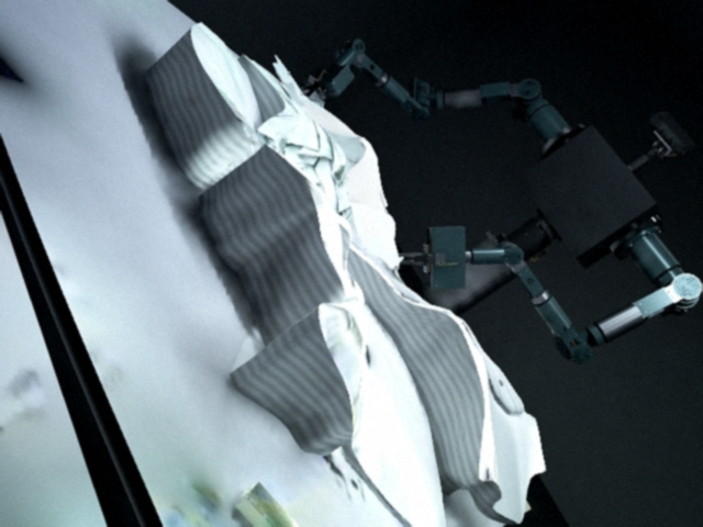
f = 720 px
[request] From the spot at pixel <380, 490>, how far is the white cloth at <361, 197>? Give it in m.
[reply] 0.75 m
[request] Tell which is farther away: the spot at pixel <270, 181> or the spot at pixel <243, 92>.
[reply] the spot at pixel <243, 92>
[request] Taking 1.2 m as the threshold, is the white cloth at <361, 197> beyond it from the camera? True or false?
[reply] true
[request] the depth at the spot at pixel <349, 209>? Give it in m.
[reply] 1.83 m
[request] So how far is the spot at pixel <243, 92> from the spot at pixel <349, 209>? Give it in m.
[reply] 0.44 m
[request] What's the distance to the spot at pixel <270, 331> from the camera position? Give it in m.
[reply] 1.15 m
[request] Which has the larger depth value, the spot at pixel <582, 149> or the spot at pixel <380, 490>?
[reply] the spot at pixel <582, 149>
[request] depth from camera for the spot at pixel <241, 147>
Give it in m.
[reply] 1.28 m
